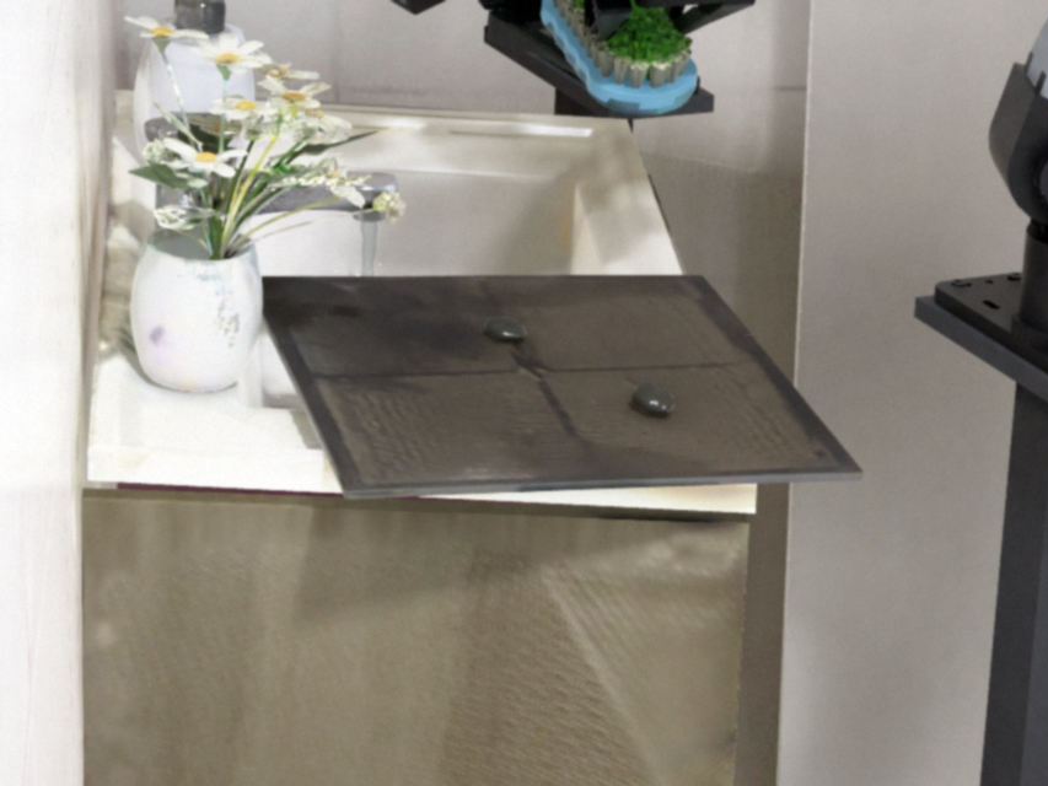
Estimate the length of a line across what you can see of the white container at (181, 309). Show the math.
True span ≈ 6.9 cm
Opposite edges: (131, 301), (260, 324)
Span in the image = sqrt((260 - 131)^2 + (324 - 301)^2) = 131 px
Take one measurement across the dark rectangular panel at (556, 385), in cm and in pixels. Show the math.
True span ≈ 27.4 cm
Opposite edges: (295, 388), (793, 384)
Span in the image = sqrt((793 - 295)^2 + (388 - 384)^2) = 498 px
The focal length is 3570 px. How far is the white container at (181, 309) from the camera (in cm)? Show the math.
Depth = focal length * true span / span in the image = 3570 * 6.9 / 131 = 188.0 cm
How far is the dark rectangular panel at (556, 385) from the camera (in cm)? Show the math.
Depth = focal length * true span / span in the image = 3570 * 27.4 / 498 = 196.4 cm
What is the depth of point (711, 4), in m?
1.983
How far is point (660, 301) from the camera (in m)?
2.056
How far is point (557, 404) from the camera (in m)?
1.896
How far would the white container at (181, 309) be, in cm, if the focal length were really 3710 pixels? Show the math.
Depth = focal length * true span / span in the image = 3710 * 6.9 / 131 = 195.4 cm
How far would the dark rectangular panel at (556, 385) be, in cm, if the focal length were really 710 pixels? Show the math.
Depth = focal length * true span / span in the image = 710 * 27.4 / 498 = 39.1 cm
